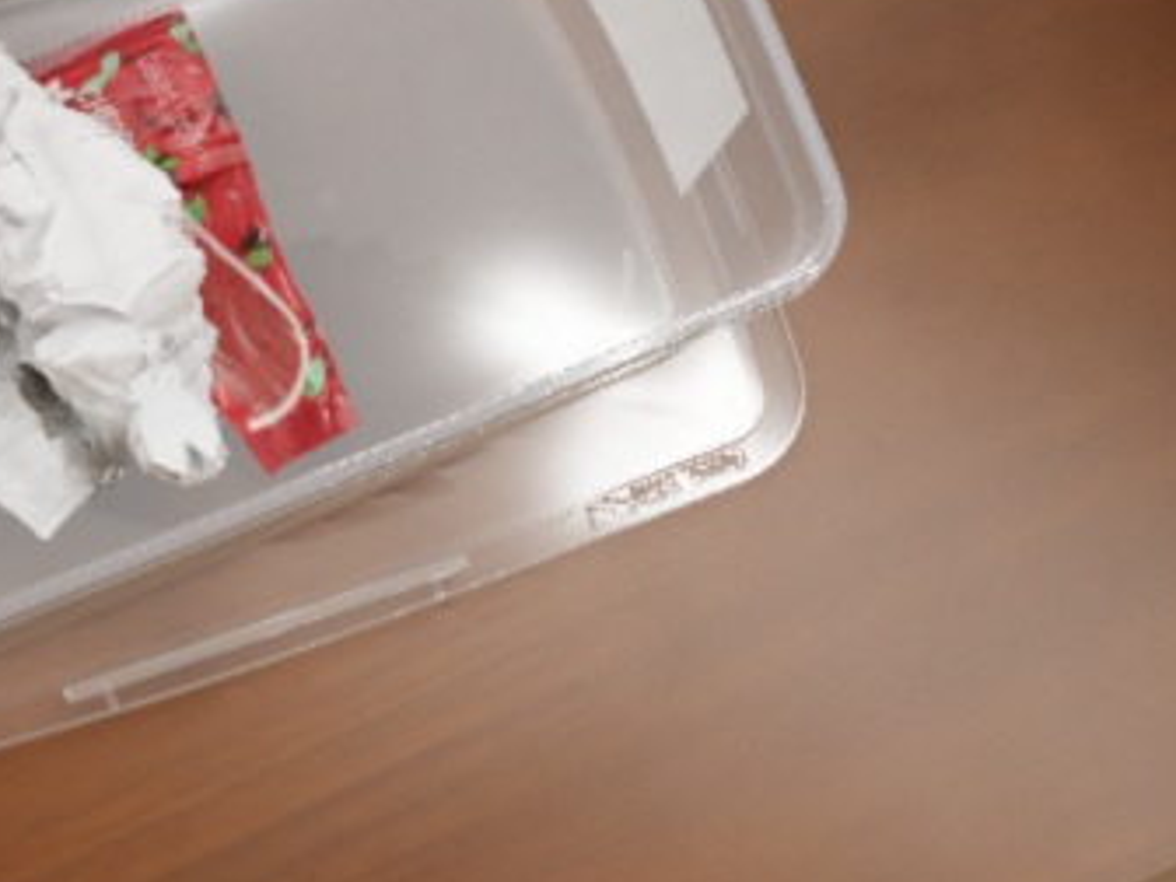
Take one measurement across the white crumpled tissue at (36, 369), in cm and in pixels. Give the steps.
Real size: about 10.1 cm
Edges: (19, 517), (67, 109)
Size in the image = sqrt((67 - 19)^2 + (517 - 109)^2) = 411 px
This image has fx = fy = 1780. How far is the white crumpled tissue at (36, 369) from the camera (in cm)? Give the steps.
Distance = focal length * real size / size in the image = 1780 * 10.1 / 411 = 43.7 cm
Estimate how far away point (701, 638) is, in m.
0.49
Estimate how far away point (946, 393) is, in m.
0.53
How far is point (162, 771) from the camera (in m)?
0.45
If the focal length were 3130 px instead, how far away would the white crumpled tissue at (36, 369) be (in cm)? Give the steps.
Distance = focal length * real size / size in the image = 3130 * 10.1 / 411 = 76.9 cm
